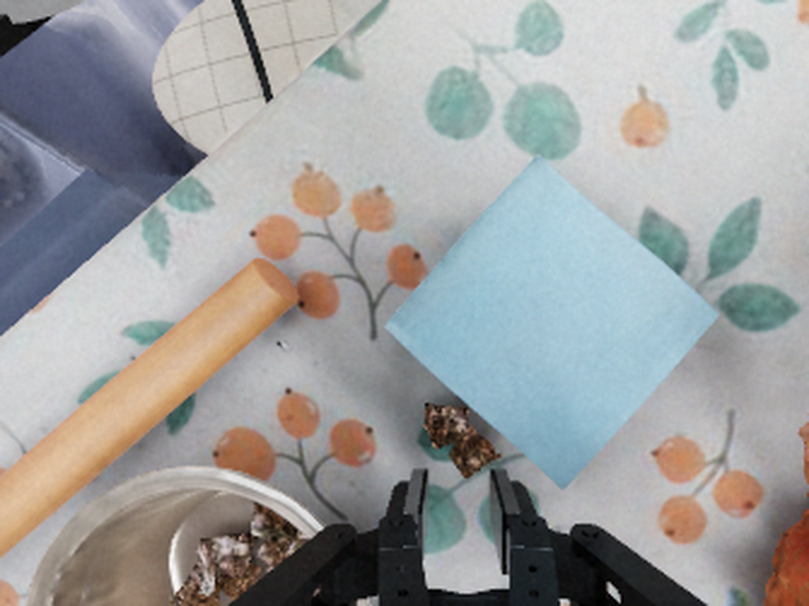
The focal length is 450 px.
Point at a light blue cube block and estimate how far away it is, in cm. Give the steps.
Location: (583, 315)
Endpoints: (459, 239), (643, 402)
Apparent size = √((643 - 459)² + (402 - 239)²) = 246 px
Physical size ≈ 7.5 cm
Distance from the camera = focal length × physical size / apparent size = 450 × 7.5 / 246 = 13.7 cm
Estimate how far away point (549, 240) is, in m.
0.135
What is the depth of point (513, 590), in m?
0.112
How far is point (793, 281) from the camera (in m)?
0.203
